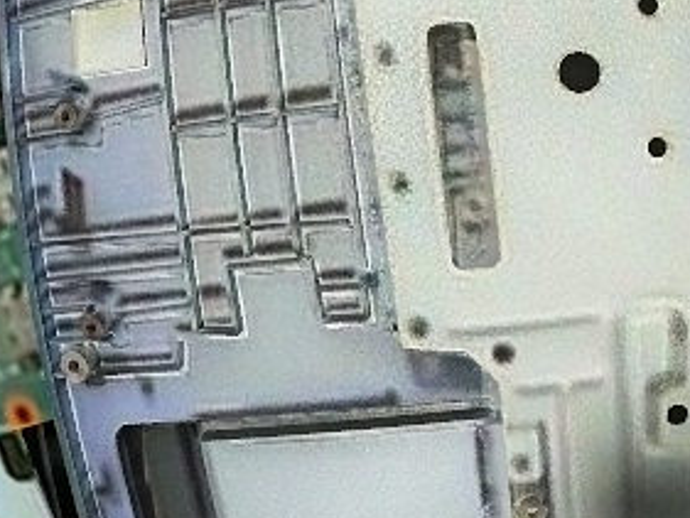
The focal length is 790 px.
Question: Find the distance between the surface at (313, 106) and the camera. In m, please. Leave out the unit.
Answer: 0.111

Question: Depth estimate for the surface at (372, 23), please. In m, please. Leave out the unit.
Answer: 0.106

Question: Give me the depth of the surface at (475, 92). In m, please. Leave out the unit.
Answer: 0.110

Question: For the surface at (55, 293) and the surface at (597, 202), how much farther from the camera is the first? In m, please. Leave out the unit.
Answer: 0.021

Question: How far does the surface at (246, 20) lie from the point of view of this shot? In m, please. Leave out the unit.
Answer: 0.114

